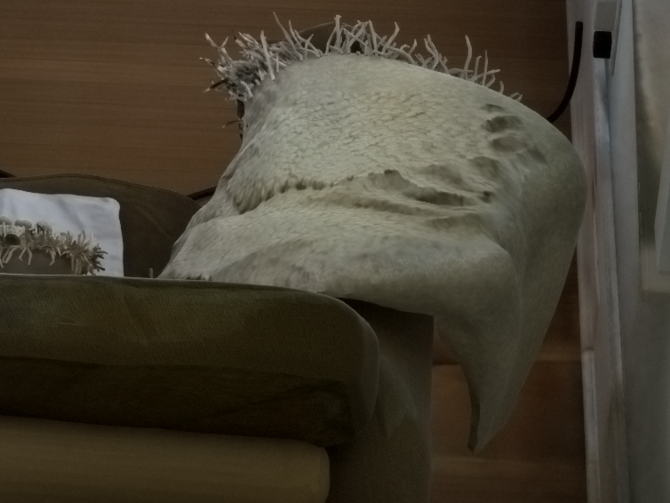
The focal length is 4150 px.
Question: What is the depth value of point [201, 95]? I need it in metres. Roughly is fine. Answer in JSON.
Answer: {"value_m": 6.1}

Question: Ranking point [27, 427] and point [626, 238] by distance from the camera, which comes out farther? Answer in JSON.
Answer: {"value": "point [626, 238]"}

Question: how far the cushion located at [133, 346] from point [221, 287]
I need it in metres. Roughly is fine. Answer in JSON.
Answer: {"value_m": 0.1}

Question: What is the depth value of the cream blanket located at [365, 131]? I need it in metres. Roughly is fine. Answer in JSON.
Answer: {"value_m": 4.7}

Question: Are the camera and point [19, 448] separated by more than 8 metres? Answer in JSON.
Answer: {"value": false}

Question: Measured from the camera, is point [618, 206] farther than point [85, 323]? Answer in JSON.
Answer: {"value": true}

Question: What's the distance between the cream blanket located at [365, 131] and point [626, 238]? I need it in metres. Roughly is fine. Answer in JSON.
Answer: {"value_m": 0.8}

